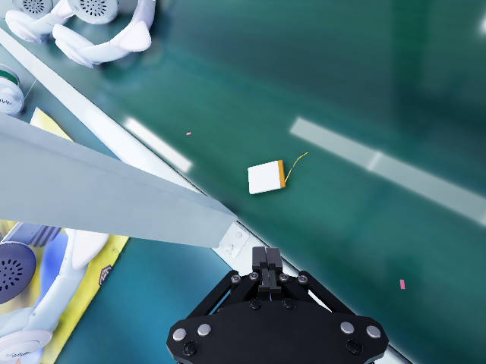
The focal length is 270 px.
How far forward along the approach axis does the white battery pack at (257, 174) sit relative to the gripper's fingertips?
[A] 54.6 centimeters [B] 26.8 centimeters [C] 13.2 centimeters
[C] 13.2 centimeters
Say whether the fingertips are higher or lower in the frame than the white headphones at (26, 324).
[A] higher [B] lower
[A] higher
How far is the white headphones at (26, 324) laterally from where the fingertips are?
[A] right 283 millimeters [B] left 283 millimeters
[B] left 283 millimeters
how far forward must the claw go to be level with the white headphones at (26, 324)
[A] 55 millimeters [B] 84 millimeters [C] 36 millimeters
[B] 84 millimeters
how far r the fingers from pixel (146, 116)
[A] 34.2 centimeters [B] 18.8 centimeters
[A] 34.2 centimeters
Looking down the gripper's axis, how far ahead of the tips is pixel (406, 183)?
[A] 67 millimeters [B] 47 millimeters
[A] 67 millimeters
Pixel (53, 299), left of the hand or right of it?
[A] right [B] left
[B] left
